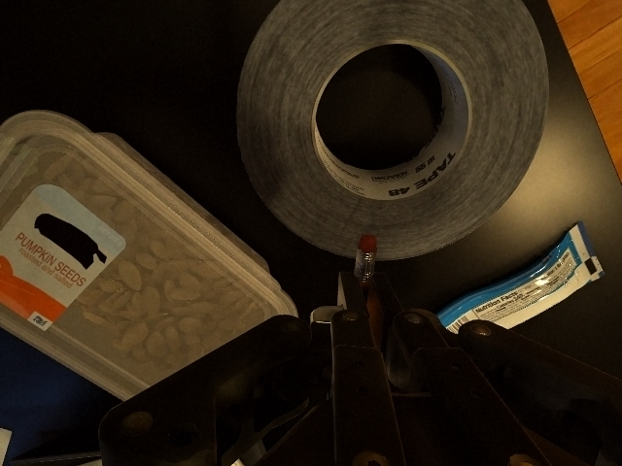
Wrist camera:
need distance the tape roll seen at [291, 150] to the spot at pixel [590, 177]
Around 20.0 centimeters.
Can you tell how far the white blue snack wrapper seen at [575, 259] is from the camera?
Around 28.9 centimeters.
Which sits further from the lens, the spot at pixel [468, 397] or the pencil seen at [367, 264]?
The pencil seen at [367, 264].
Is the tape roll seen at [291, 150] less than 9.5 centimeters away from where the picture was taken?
No.
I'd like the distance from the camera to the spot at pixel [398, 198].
Around 22.1 centimeters.
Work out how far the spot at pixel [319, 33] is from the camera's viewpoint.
Around 18.6 centimeters.
